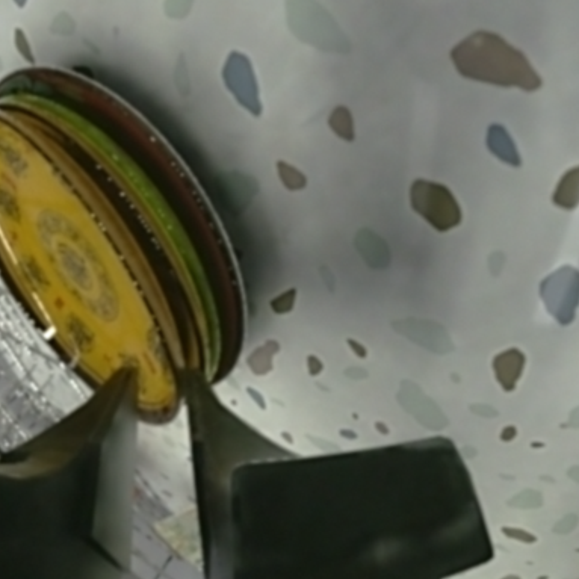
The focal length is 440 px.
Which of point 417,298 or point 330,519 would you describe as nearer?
point 330,519

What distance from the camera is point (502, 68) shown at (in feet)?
0.260

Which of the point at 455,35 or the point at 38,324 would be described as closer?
the point at 455,35

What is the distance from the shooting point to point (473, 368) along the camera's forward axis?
0.132m

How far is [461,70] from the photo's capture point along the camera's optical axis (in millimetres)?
84

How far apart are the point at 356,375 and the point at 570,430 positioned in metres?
0.083

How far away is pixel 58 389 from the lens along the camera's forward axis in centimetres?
45.0

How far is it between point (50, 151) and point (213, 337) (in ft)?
0.257

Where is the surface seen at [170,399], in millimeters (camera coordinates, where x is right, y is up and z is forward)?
(-43, -41, 155)

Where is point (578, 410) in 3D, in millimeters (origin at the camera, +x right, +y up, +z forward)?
(95, -37, 118)

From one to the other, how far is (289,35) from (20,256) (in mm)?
179

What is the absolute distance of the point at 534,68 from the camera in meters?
0.076

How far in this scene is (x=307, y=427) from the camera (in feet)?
0.668

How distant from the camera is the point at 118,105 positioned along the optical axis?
109 millimetres

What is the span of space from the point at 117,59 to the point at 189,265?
0.247 ft

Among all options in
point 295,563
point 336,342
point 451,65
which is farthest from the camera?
point 336,342

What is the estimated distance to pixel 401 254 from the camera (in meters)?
0.122
